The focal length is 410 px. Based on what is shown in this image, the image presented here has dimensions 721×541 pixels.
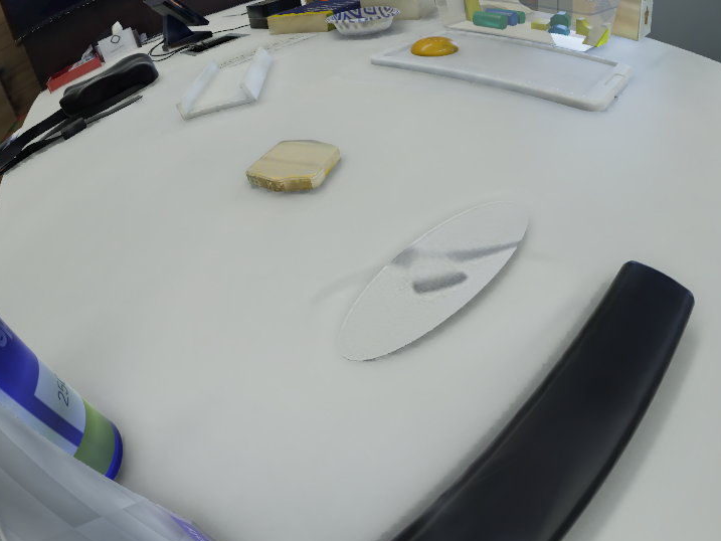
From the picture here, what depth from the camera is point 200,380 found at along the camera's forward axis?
0.201 metres

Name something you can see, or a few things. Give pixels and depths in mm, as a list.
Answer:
- black bag (86,101): 673 mm
- black curved bar (572,459): 124 mm
- plastic bin lid (538,76): 417 mm
- white box (112,50): 1277 mm

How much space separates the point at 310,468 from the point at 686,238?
26.8 centimetres

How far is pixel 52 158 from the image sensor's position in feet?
1.746

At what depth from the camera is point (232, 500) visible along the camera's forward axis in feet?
0.502

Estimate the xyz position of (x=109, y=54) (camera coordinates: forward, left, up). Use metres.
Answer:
(1.277, 1.032, 0.863)

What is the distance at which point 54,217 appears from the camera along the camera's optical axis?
14.58 inches

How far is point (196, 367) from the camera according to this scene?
0.207 m

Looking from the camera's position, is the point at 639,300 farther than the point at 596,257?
No

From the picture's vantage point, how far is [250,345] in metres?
0.214

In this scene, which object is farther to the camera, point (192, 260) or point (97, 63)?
point (97, 63)

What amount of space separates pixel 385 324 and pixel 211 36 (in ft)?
3.905

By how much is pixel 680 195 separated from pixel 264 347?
1.032 feet

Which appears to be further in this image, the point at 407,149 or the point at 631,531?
the point at 407,149

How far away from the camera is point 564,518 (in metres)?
0.110

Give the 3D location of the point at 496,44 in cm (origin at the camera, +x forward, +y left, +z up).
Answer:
(52.9, -20.7, 34.1)

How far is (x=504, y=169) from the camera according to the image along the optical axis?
0.295 metres

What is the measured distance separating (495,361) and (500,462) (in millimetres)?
61
